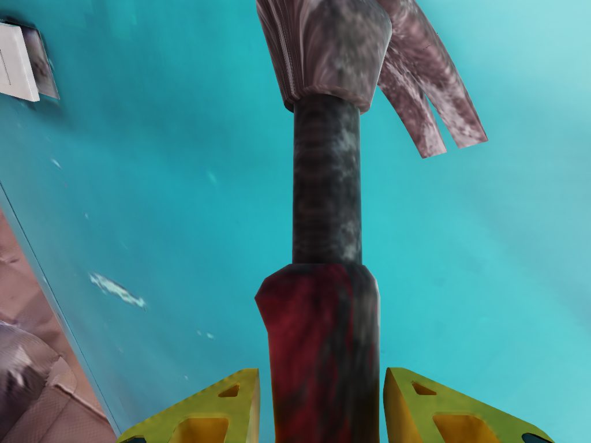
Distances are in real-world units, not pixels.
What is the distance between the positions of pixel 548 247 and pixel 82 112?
398 mm

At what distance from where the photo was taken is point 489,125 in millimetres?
202

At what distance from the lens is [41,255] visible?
1.872 feet

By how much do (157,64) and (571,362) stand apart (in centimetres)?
38.2

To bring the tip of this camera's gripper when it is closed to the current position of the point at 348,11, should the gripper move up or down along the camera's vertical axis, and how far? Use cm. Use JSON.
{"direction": "up", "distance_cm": 10.2}

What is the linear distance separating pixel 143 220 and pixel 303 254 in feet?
1.139

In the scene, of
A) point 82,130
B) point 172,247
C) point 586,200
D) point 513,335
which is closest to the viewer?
point 586,200

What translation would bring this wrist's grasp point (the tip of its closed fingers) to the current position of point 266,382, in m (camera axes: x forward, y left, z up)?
(0.381, 0.046, -0.172)

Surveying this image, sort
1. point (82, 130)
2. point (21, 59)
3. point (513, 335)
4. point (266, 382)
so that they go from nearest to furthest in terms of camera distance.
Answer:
1. point (513, 335)
2. point (21, 59)
3. point (82, 130)
4. point (266, 382)

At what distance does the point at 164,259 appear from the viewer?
0.423 m

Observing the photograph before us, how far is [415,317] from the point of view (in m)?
0.305

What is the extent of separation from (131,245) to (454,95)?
0.404 m

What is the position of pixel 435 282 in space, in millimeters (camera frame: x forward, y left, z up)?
(276, -108, -47)

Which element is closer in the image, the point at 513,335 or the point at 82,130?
the point at 513,335

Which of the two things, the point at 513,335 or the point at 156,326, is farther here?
the point at 156,326

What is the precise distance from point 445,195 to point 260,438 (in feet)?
1.802

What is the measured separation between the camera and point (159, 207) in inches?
14.67

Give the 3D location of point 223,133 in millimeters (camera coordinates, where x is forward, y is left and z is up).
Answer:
(284, 57, 70)

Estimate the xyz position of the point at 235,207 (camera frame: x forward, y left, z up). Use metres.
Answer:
(0.324, 0.054, 0.013)

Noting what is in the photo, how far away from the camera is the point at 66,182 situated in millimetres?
422

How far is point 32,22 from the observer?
30.7cm

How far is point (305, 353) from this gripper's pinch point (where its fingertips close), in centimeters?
2.2

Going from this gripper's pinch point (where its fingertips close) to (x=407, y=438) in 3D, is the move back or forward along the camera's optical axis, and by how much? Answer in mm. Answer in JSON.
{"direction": "back", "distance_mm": 22}

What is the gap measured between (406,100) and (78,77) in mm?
303

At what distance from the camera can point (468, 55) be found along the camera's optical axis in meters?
0.188

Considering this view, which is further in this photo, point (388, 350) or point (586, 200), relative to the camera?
point (388, 350)

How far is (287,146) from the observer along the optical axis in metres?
0.266
